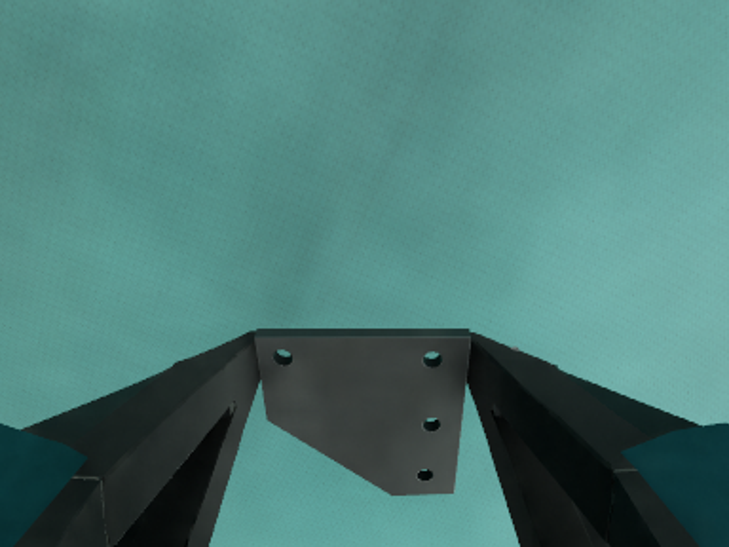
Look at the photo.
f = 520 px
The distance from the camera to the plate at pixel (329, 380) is thirteen centimetres.
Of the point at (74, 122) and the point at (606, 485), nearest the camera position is the point at (606, 485).
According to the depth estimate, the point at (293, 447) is twenty-three centimetres from the camera.
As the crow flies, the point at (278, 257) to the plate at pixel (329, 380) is seven centimetres.
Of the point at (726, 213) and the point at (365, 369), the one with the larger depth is the point at (726, 213).
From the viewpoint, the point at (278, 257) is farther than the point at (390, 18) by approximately four centimetres.
